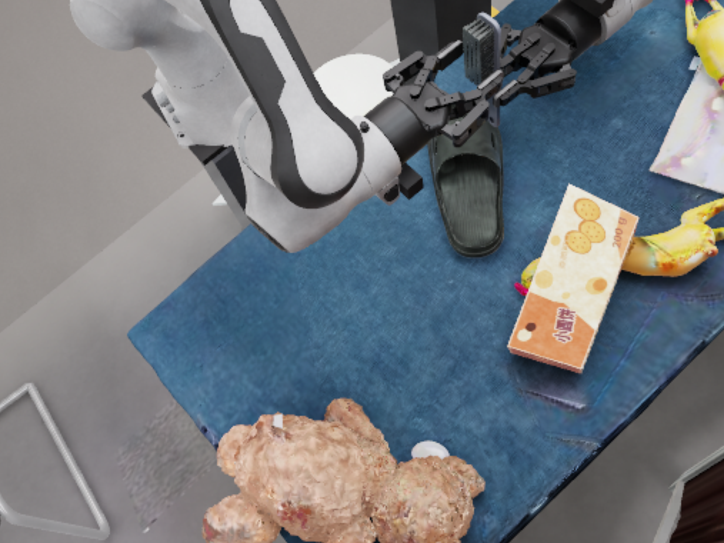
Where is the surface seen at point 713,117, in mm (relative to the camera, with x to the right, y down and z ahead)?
(524, -229, 1132)

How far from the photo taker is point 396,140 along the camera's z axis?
33.80 inches

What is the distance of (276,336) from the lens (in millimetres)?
1098

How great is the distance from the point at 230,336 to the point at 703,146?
756mm

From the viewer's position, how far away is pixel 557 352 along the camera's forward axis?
0.96m

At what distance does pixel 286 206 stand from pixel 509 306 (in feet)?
1.31

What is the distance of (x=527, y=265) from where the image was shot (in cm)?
108.4

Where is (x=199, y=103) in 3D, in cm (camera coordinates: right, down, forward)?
(-26.0, -26.7, 116.7)

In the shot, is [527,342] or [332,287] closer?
[527,342]

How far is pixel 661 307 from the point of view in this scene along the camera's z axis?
102.9 cm

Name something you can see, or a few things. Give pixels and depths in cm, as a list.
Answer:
- brown teddy bear [330, 492]: 85.9 cm
- snack box [569, 332]: 96.6 cm
- light grey brush [487, 42]: 88.2 cm
- yellow rubber chicken [650, 259]: 101.1 cm

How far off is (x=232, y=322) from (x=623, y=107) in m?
0.69

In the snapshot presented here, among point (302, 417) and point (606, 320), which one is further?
point (606, 320)

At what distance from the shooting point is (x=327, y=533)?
0.88 m

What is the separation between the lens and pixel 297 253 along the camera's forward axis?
1149mm

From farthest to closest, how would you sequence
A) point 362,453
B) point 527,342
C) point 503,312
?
point 503,312
point 527,342
point 362,453

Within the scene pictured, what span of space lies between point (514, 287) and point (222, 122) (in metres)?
0.54

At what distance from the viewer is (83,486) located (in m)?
1.77
